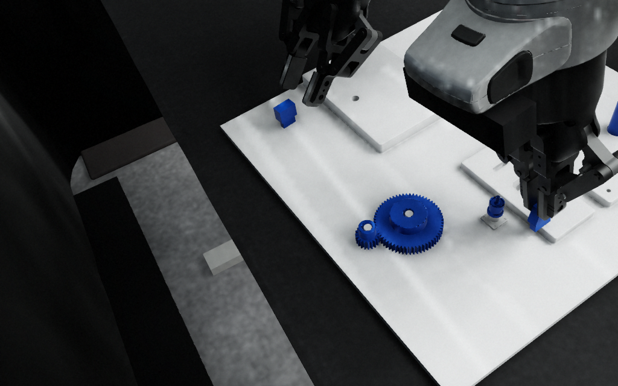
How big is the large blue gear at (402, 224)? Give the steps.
Physical span: about 5.9 cm
Edge pixels: (377, 229), (442, 218)
Span in pixels = sqrt((442 - 377)^2 + (229 - 218)^2) = 66 px
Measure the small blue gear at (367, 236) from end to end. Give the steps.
Physical span: about 2.5 cm
Edge pixels: (367, 220), (367, 247)
Span in pixels = 247 - 220 = 27 px
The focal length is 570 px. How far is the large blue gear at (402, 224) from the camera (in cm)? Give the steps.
Depth = focal length * physical span / span in pixels = 570 * 5.9 / 66 = 51.0 cm
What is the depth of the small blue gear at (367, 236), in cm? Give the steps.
Depth = focal length * physical span / span in pixels = 570 * 2.5 / 27 = 52.8 cm
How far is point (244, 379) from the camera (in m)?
1.37
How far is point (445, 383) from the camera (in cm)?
42.7
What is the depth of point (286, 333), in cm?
47.7
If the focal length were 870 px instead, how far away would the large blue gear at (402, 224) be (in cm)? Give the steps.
Depth = focal length * physical span / span in pixels = 870 * 5.9 / 66 = 77.8 cm
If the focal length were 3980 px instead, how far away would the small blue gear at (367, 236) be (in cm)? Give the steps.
Depth = focal length * physical span / span in pixels = 3980 * 2.5 / 27 = 368.5 cm
